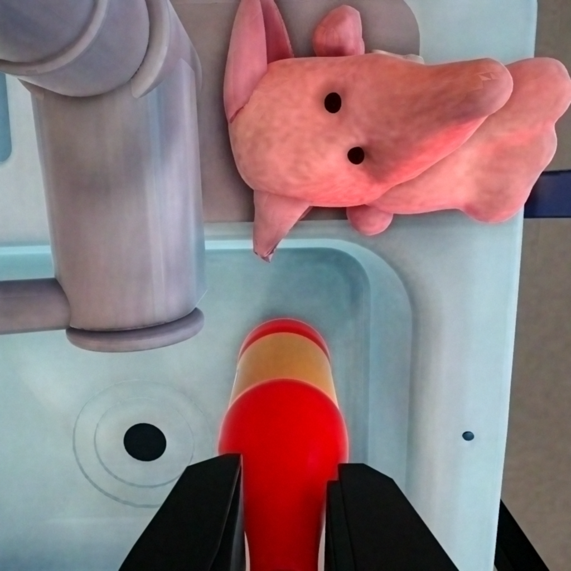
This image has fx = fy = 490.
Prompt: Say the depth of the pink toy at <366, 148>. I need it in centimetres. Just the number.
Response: 9.0

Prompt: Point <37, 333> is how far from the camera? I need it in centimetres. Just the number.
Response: 19.6

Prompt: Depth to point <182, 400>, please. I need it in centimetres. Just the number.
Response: 20.5

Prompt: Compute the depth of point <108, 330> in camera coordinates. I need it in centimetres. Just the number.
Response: 8.4

